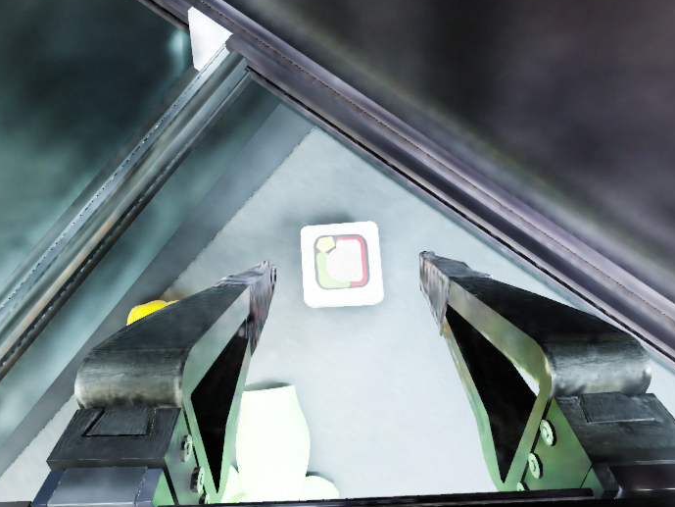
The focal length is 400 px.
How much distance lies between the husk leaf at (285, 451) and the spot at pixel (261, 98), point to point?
The distance of the husk leaf at (285, 451) from the spot at pixel (261, 98) is about 18.4 centimeters.
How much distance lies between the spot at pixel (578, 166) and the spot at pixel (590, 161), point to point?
The distance of the spot at pixel (578, 166) from the spot at pixel (590, 161) is about 0.6 centimeters.
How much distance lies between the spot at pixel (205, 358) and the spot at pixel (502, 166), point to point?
The distance of the spot at pixel (205, 358) from the spot at pixel (502, 166) is about 16.7 centimeters.
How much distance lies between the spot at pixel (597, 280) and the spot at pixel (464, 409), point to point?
The distance of the spot at pixel (597, 280) from the spot at pixel (464, 409) is about 9.1 centimeters.
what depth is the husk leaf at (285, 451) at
The distance between the lens and the husk leaf at (285, 451) is 18.4 centimeters.
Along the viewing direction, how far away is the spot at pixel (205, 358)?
The spot at pixel (205, 358) has a depth from the camera of 9.1 centimeters.
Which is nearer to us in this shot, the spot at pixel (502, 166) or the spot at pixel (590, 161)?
Between the spot at pixel (502, 166) and the spot at pixel (590, 161), the one more in the foreground is the spot at pixel (590, 161).
